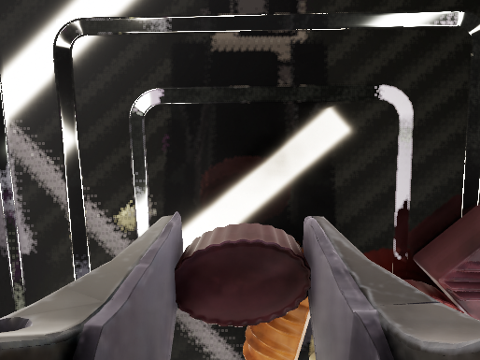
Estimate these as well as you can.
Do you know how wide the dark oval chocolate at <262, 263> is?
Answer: Approximately 1.4 inches.
